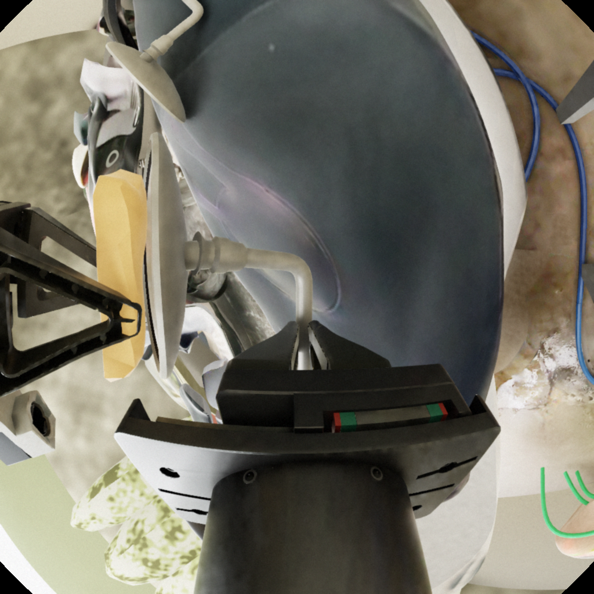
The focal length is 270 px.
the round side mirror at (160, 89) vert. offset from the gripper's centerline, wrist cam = up: 0.161 m
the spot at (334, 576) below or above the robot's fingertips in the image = below
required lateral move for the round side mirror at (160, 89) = left
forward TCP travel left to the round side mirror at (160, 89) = 0.067 m
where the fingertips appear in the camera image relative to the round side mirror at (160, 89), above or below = below
